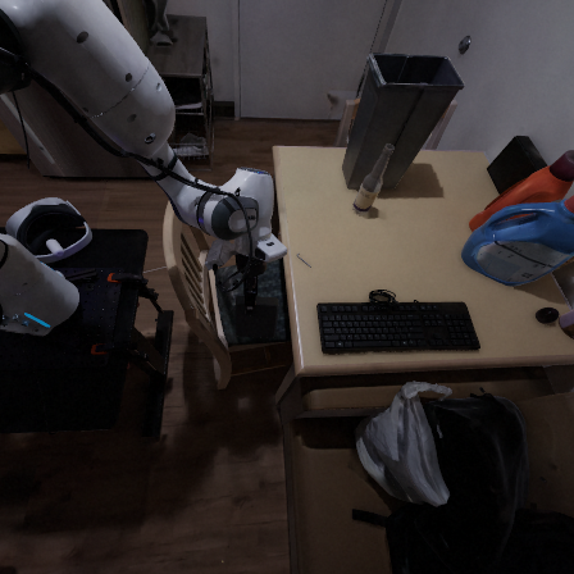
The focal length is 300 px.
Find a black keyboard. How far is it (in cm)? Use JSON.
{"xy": [363, 324], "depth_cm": 82.8}
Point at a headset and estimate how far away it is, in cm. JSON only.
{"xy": [39, 228], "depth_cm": 91.4}
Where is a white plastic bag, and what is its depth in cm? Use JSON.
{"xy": [415, 479], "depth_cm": 71.5}
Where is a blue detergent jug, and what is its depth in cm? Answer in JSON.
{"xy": [528, 251], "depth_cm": 83.6}
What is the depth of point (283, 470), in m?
1.360
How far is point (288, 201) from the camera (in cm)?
103.9
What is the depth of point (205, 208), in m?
0.568
